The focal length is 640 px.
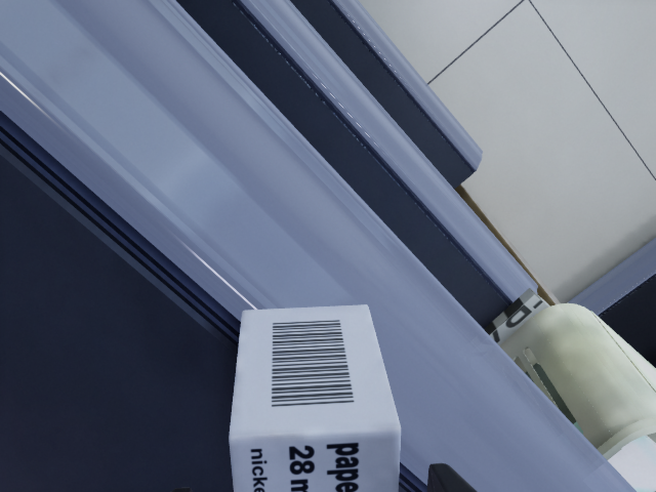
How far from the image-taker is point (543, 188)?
109.7cm

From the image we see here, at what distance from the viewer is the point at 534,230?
3.700 feet

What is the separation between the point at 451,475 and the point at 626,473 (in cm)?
47.6

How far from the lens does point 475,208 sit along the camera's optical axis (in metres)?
0.924

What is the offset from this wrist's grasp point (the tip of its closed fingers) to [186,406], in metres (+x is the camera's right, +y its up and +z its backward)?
(-0.026, 0.011, -0.022)

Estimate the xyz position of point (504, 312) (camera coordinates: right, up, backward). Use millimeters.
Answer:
(173, -65, -624)

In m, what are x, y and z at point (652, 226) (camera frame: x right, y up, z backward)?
(0.581, 0.036, -1.138)

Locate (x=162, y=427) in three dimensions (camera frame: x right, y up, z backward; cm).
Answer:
(-3.5, -3.8, -13.3)

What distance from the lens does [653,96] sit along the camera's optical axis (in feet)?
3.422

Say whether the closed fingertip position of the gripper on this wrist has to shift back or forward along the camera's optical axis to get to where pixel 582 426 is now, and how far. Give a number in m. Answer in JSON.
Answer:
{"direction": "forward", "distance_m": 0.383}

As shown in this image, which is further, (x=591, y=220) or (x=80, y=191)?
(x=591, y=220)

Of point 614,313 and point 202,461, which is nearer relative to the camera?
point 202,461

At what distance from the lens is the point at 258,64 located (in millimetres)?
519

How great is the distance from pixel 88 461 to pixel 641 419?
441 millimetres

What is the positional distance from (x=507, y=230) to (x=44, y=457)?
1063 millimetres

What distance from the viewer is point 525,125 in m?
1.050

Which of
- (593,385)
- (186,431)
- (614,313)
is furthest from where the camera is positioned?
(614,313)

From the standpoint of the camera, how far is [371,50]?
88.2 centimetres

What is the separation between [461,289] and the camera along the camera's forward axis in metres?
0.615

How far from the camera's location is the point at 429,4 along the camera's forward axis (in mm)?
965

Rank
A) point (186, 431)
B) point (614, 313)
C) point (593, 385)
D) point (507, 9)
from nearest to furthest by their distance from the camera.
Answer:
point (186, 431) → point (593, 385) → point (507, 9) → point (614, 313)

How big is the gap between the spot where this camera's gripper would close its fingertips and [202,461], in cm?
3.7

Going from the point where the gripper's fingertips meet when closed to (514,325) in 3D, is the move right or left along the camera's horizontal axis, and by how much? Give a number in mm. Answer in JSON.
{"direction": "right", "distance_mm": 183}

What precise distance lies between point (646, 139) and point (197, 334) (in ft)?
3.673

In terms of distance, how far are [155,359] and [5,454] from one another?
40mm

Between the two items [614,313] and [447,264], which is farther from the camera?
[614,313]
